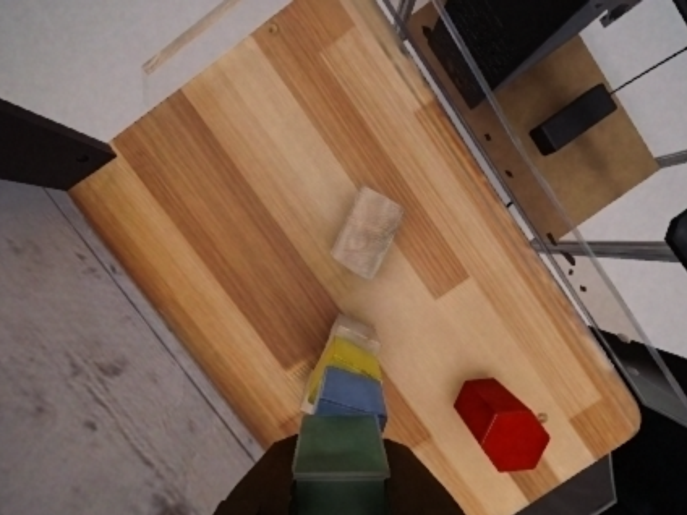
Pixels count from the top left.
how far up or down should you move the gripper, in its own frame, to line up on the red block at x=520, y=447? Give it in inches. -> Move 1.0 in down.
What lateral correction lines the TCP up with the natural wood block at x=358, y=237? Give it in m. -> 0.012 m right.
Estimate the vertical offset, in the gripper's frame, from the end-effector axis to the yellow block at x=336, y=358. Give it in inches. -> You'd move 1.3 in up.
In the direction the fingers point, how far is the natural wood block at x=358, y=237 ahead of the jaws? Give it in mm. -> Roughly 49 mm.
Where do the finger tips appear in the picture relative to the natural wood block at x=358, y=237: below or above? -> In the picture, the finger tips are below the natural wood block at x=358, y=237.
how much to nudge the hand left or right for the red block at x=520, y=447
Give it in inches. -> 4.3 in right, approximately.
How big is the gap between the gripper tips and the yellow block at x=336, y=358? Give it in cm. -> Around 4.5 cm to the yellow block at x=336, y=358.
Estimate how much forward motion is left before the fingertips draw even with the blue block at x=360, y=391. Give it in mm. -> Looks like 17 mm.
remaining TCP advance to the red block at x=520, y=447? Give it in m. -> 0.064 m along the approach axis.
